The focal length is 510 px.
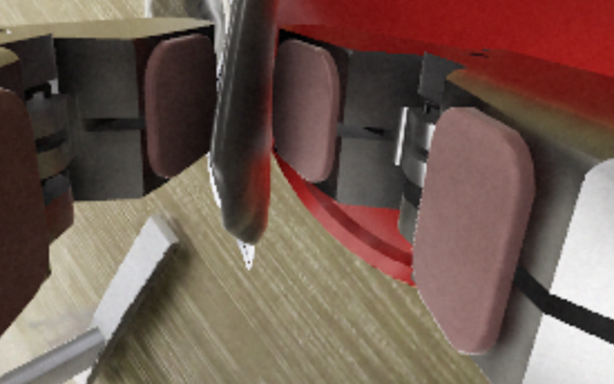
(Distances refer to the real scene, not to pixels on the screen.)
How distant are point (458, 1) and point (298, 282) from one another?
569 mm

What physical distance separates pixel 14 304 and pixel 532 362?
63 mm

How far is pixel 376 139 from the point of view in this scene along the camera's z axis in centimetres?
10.5

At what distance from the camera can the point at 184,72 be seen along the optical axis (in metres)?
0.110

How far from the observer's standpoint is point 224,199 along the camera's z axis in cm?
11.6

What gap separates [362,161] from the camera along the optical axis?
107 mm

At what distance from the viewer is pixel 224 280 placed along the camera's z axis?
81.3cm

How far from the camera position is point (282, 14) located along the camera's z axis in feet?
0.745

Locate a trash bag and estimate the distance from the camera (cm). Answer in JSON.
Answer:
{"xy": [248, 139], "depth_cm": 11.9}

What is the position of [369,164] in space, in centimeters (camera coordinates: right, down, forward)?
(1.3, -0.6, 10.7)

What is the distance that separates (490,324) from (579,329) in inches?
0.42

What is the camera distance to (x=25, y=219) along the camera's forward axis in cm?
6.7

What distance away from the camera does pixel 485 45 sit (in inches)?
7.02

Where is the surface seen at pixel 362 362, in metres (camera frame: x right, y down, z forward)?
(0.073, 0.225, 0.678)
